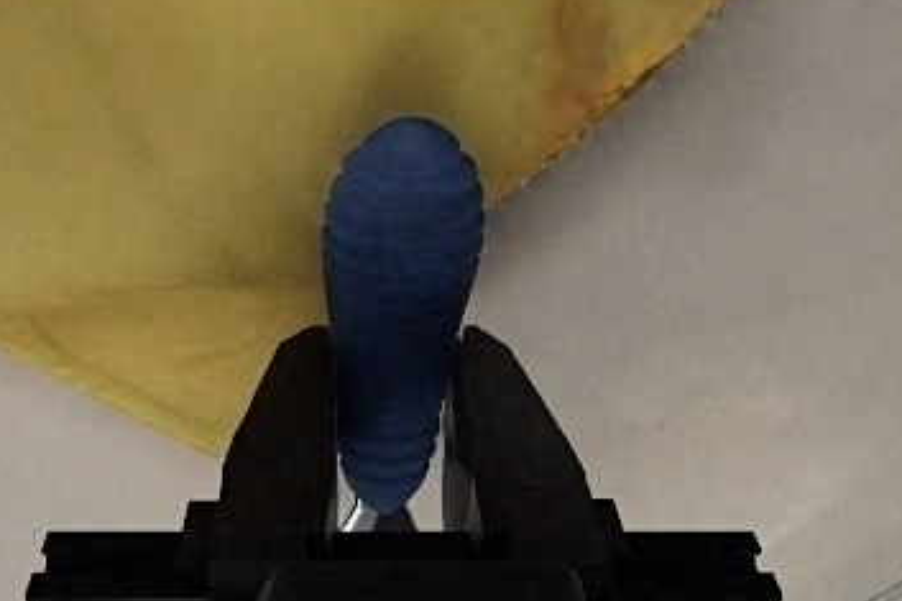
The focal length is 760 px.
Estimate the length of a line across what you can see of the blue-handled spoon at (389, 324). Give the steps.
True span ≈ 2.1 cm
Edges: (330, 324), (459, 324)
Span in pixels = 459 - 330 = 129 px
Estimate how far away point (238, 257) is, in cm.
13.7
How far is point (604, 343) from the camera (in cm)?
17.9
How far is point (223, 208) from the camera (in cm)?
13.3
